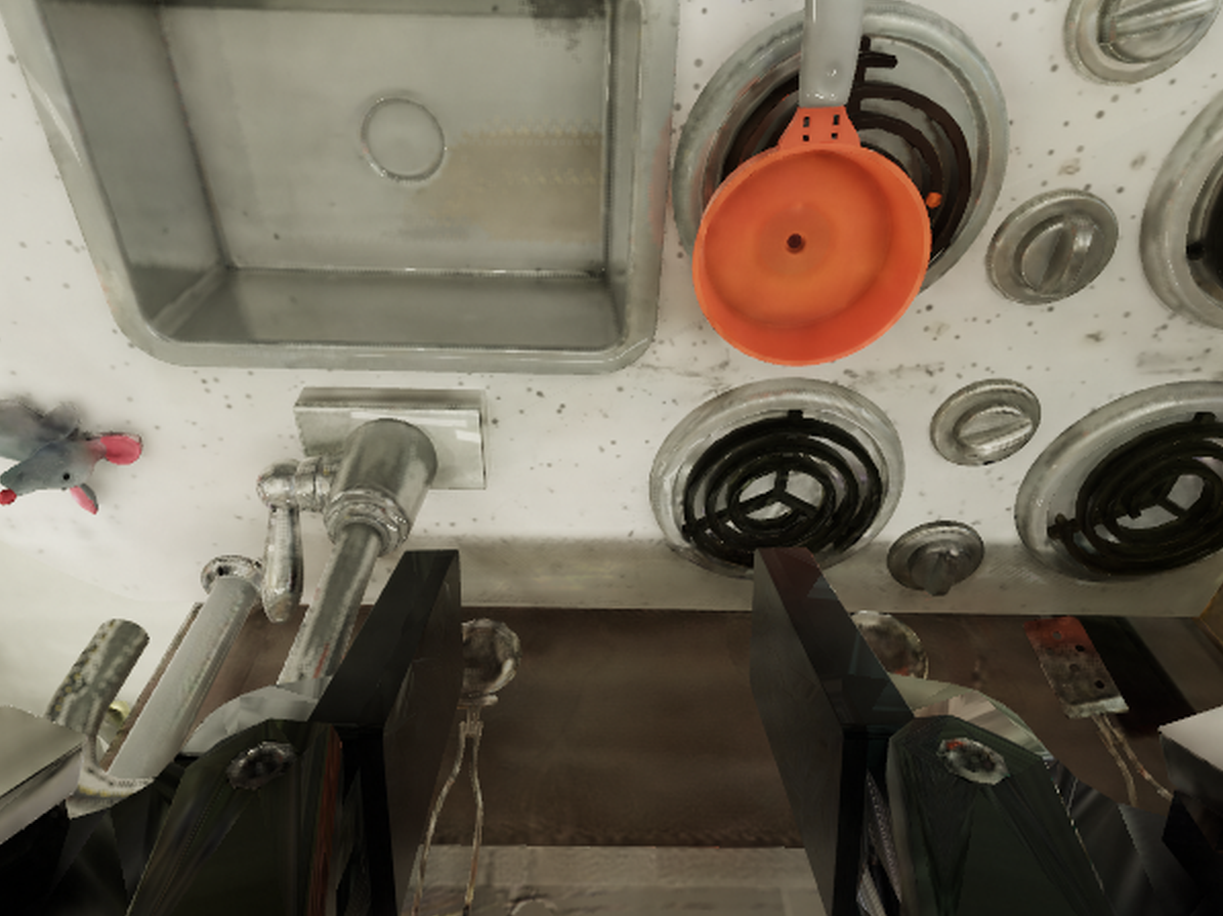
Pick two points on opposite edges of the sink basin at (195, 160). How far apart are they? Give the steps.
Physical span ≈ 25.3 cm
Edges: (47, 137), (669, 155)
Span in the image = √((669 − 47)² + (155 − 137)²) = 622 px
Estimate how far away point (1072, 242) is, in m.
0.298
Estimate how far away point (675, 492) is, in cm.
38.7
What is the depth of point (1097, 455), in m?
0.373
